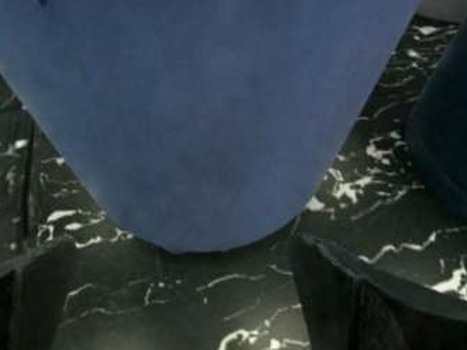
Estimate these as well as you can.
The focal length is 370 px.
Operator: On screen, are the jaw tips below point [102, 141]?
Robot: Yep.
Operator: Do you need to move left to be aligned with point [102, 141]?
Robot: yep
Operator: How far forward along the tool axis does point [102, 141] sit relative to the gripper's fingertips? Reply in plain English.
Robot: The forward distance from the fingertips along the gripper's pointing direction to point [102, 141] is 1.5 inches.
